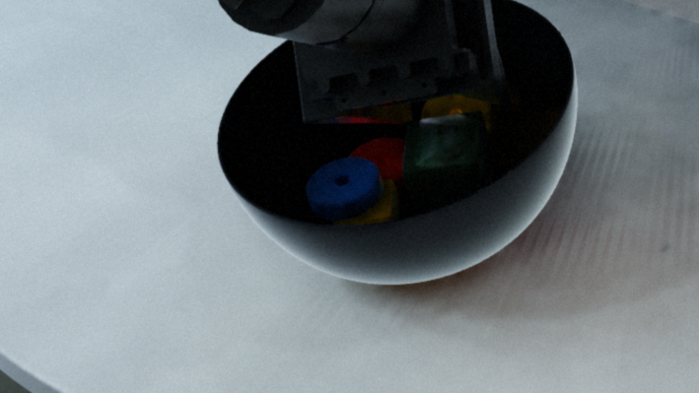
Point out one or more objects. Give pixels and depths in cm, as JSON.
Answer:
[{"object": "blue round toy block", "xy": [354, 197], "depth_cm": 124.1}]

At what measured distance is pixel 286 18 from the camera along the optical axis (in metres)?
1.101

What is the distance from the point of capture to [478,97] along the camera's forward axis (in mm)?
1224

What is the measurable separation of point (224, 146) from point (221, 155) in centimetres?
1.3

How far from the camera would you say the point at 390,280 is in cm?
120.1

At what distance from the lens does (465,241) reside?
1.177 m

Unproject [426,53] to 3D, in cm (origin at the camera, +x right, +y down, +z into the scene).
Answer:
(3.5, -6.5, 118.6)

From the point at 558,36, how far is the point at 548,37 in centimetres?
1.6

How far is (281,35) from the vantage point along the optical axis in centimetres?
111.0

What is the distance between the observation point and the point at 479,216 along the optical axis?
1.167m

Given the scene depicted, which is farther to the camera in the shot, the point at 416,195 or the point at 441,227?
the point at 416,195

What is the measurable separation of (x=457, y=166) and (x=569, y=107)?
6.9cm

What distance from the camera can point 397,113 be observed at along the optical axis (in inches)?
50.39

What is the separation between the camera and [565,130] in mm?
1190

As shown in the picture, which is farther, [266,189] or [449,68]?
[266,189]

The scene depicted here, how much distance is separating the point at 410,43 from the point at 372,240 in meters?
0.093

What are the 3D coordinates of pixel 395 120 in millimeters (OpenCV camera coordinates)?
(23, -37, 1277)

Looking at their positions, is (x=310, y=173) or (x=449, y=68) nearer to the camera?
(x=449, y=68)
